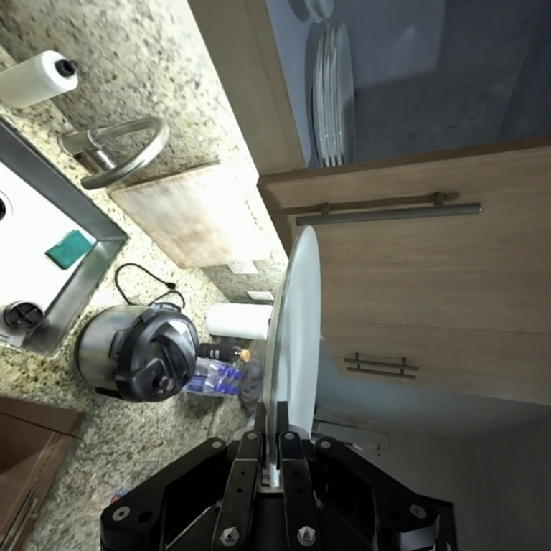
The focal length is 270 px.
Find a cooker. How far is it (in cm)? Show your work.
Pixel: (144, 367)
Edges: (123, 347), (195, 369)
Span in the image = sqrt((195 - 123)^2 + (369 - 347)^2) = 75 px
Real span: about 17.8 cm
Depth = focal length * real span / span in the image = 270 * 17.8 / 75 = 64.1 cm
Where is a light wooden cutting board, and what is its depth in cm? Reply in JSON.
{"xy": [196, 234], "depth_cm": 88.5}
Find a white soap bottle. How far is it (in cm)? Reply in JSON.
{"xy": [26, 85], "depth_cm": 51.6}
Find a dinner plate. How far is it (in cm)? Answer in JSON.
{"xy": [281, 359], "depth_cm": 24.5}
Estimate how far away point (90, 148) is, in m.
0.657
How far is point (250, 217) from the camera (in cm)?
80.7
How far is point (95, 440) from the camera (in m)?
0.747
